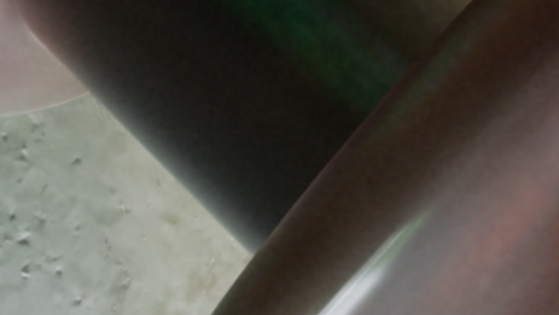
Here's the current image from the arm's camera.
What's the distance between the surface at (x=123, y=75) and the surface at (x=169, y=106)? No need to be exact. 1 centimetre
Tell me how far into the scene the surface at (x=523, y=254) sits, measured from the camera. No need to be exact. 7 centimetres
Give me the depth of the surface at (x=169, y=106). No need to be exact. 10 centimetres
what depth is the surface at (x=197, y=18) at
No need to be exact. 9 centimetres
Which of the surface at (x=232, y=281) and the surface at (x=123, y=75) is at the greater distance from the camera? the surface at (x=232, y=281)
From the surface at (x=232, y=281), how far is the surface at (x=390, y=10)? No need to be exact. 130 centimetres
Is the surface at (x=390, y=10) less than 11 centimetres out from the lens? True or false? true
